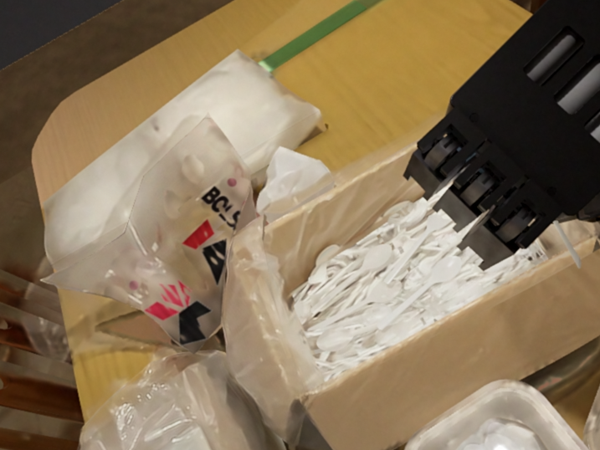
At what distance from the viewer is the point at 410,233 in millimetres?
643

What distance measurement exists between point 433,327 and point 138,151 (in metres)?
0.655

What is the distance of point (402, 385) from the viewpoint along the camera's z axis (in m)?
0.469

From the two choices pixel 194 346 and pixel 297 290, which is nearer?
pixel 194 346

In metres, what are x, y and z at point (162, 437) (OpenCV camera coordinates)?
(-0.149, 0.232, 0.571)

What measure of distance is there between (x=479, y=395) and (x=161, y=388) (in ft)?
1.151

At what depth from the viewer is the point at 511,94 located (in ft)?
1.008

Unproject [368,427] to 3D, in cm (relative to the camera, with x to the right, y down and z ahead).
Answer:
(6.4, 19.0, 47.8)

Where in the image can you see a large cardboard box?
(529, 303)

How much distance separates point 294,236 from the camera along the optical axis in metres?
0.601

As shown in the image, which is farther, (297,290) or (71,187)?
(71,187)

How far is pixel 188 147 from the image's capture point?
67.3 cm

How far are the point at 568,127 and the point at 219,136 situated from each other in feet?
1.501

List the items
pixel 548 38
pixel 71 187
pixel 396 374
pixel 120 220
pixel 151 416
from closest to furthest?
pixel 548 38 < pixel 396 374 < pixel 151 416 < pixel 120 220 < pixel 71 187

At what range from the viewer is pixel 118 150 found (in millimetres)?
953

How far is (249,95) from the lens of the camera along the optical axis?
92.7cm

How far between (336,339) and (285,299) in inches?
2.97

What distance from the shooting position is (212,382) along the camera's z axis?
580mm
